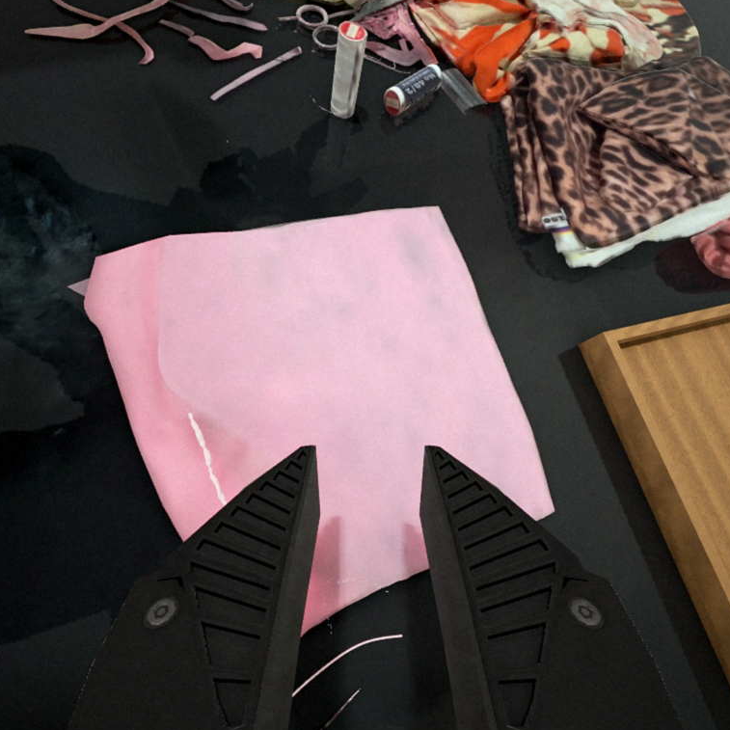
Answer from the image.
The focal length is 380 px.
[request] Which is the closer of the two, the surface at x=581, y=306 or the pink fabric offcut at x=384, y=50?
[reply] the surface at x=581, y=306
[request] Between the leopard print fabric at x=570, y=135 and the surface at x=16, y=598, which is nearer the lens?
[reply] the surface at x=16, y=598
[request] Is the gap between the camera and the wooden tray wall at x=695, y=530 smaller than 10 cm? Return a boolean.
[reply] false
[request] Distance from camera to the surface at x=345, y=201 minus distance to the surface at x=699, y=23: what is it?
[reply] -19.0 cm
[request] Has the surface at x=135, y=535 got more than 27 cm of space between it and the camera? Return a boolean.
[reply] false
